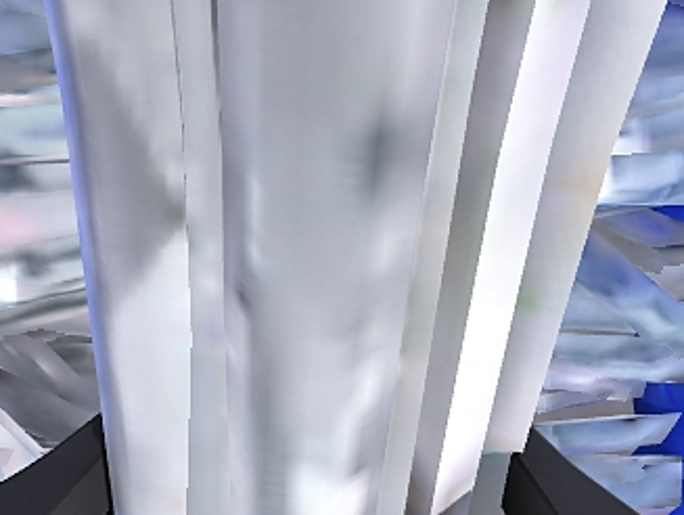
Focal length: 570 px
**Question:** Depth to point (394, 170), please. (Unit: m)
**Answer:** 0.045 m

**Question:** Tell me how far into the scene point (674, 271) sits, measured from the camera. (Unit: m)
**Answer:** 0.238 m

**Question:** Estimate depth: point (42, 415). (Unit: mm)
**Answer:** 223 mm

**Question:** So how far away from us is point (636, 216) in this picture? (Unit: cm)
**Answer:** 23.5 cm

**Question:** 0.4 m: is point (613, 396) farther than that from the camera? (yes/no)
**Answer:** no

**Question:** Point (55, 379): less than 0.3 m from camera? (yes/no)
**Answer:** yes

